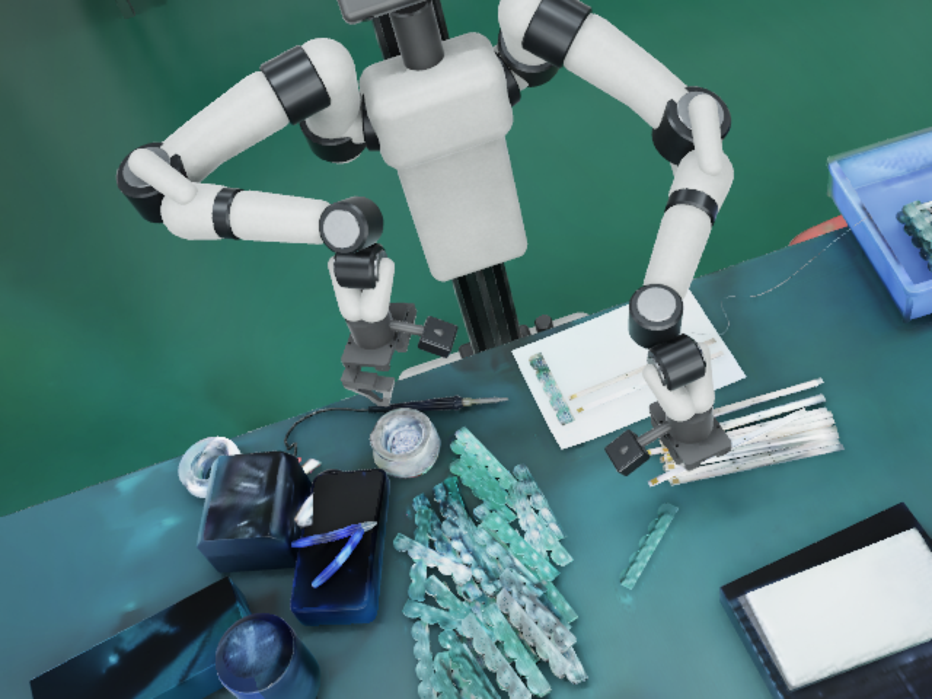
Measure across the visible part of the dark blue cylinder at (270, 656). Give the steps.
Actual size: about 12.3 cm
Endpoints: (215, 656), (313, 656)
Apparent size = 313 - 215 = 98 px
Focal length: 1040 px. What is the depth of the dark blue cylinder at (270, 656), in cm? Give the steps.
Depth = focal length * actual size / apparent size = 1040 * 12.3 / 98 = 130.5 cm
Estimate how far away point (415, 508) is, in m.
1.47
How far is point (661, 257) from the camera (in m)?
1.26
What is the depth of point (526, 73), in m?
1.46
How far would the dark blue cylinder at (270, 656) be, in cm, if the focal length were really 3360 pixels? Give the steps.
Depth = focal length * actual size / apparent size = 3360 * 12.3 / 98 = 421.7 cm
